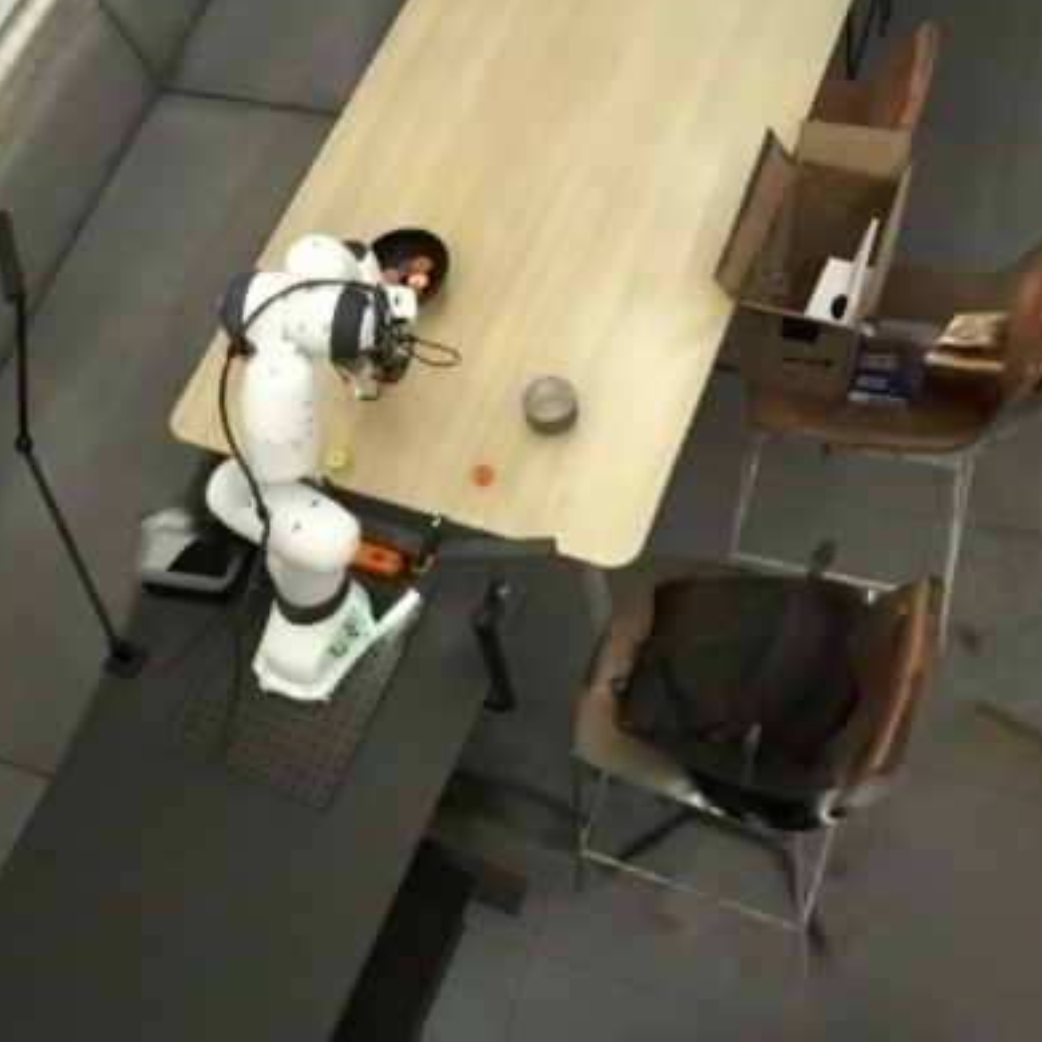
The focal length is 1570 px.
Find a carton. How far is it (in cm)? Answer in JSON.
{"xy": [821, 364], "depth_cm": 291.0}
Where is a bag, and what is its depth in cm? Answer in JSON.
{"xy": [741, 712], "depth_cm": 248.8}
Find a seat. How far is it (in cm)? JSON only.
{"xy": [875, 736], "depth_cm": 243.9}
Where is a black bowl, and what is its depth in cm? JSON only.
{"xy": [388, 249], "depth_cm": 300.9}
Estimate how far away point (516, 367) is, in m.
2.85
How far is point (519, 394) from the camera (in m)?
2.82
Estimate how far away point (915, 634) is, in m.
2.46
